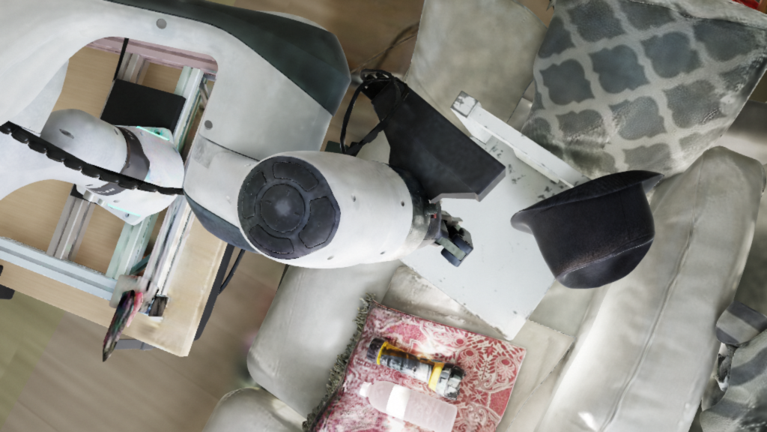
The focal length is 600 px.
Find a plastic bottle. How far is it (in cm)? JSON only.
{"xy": [410, 411], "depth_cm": 118.4}
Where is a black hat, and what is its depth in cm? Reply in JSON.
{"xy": [616, 209], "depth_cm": 77.0}
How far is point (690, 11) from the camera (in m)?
1.06
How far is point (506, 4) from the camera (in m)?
1.19
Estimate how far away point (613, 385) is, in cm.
93.2
